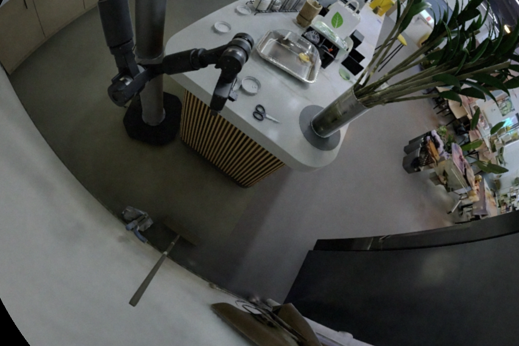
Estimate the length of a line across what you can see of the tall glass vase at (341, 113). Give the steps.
Physical span: about 11.6 cm
Edges: (333, 100), (348, 123)
Span in pixels = sqrt((348 - 333)^2 + (123 - 100)^2) = 27 px
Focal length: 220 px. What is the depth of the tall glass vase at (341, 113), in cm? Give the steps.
Depth = focal length * physical span / span in pixels = 220 * 11.6 / 27 = 94.5 cm
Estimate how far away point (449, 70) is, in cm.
46.1
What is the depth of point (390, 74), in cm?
73.5
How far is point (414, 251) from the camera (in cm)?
100.2
